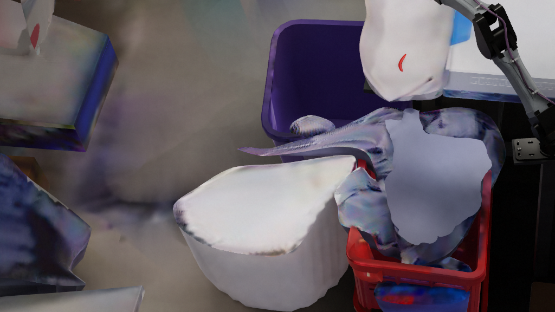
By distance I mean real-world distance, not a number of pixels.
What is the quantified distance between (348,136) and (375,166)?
130mm

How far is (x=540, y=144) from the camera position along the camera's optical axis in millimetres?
3448

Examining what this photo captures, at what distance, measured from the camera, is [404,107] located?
12.839 feet

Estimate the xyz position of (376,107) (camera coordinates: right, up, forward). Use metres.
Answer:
(0.356, 0.175, 4.449)

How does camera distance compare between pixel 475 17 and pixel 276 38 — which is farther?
pixel 276 38

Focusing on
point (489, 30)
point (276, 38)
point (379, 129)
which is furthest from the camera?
point (276, 38)

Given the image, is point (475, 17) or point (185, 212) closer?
point (475, 17)

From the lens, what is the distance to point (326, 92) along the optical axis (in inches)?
174.18

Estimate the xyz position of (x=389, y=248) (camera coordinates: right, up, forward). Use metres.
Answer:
(0.327, -0.268, 3.586)

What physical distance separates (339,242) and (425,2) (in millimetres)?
804

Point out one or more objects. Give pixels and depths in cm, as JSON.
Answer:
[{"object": "blue-grey fabric", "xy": [430, 207], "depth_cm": 353.6}]

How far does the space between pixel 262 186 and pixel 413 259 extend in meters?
0.541

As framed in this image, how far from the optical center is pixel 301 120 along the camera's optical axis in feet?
12.880

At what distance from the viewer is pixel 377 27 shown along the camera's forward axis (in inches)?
150.70

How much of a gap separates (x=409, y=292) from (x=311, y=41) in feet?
3.480

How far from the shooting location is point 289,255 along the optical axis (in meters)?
3.708

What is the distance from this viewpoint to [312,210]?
3691 millimetres

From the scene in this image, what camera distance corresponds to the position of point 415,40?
378.2 centimetres
